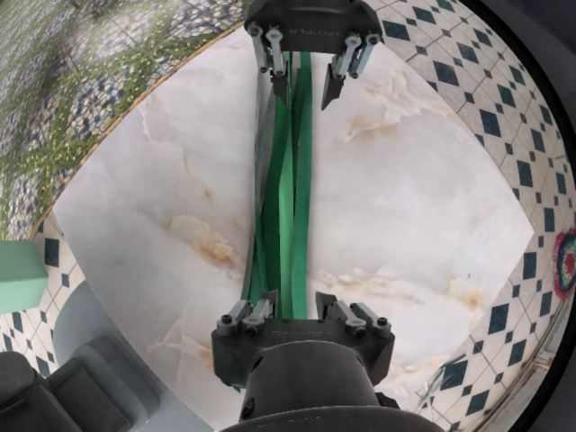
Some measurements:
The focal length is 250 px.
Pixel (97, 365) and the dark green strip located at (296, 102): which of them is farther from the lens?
Pixel (97, 365)
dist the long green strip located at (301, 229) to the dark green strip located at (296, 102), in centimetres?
Roughly 16.3 cm
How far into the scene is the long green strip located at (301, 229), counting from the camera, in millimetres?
Roughly 282 mm
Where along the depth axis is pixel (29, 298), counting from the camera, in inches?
Roughly 25.0 in
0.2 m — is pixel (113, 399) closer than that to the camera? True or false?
False
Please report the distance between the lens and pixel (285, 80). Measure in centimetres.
Roughly 19.2 cm
